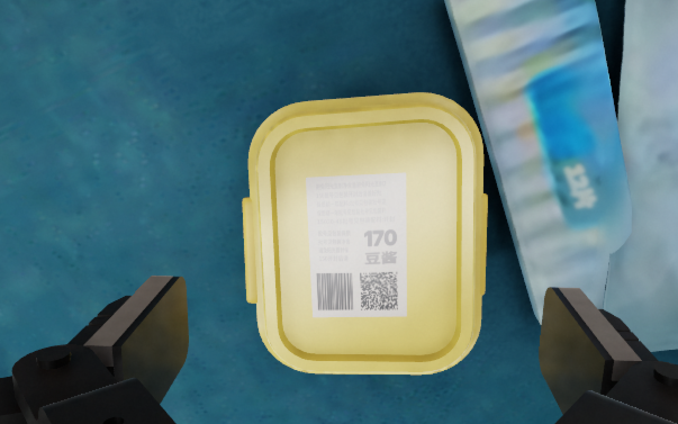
Next, the distance between the point at (440, 62) and the point at (624, 147). Answer in centimeters.

~7.9 cm

what depth is the point at (289, 194) at
Answer in centimeters.

~19.5 cm

How far away from the viewer does the point at (81, 179) sit, in centimeters?

~25.5 cm

